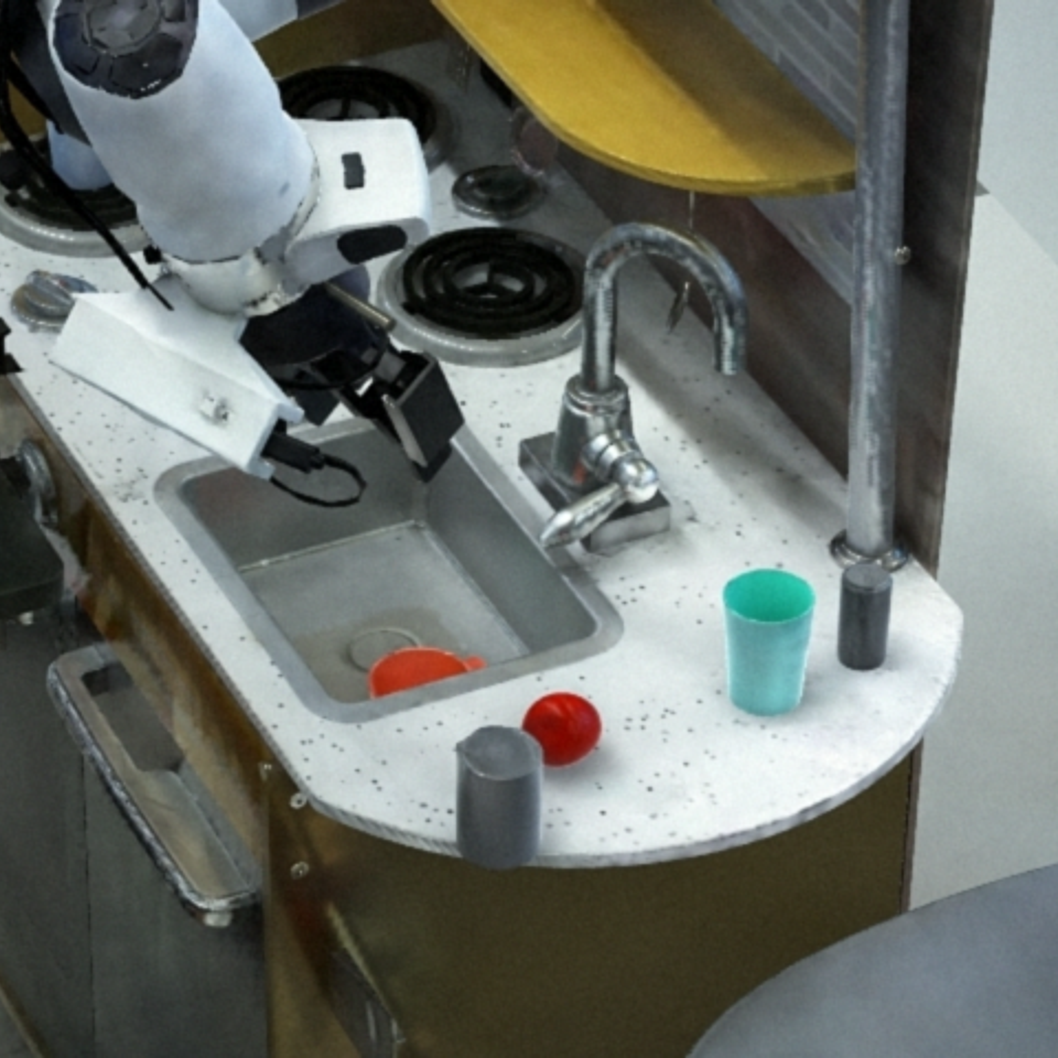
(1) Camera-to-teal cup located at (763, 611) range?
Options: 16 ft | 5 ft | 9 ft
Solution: 9 ft
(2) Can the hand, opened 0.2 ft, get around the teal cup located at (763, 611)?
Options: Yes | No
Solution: Yes
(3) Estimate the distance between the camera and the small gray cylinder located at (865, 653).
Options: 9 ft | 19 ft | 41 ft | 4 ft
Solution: 9 ft
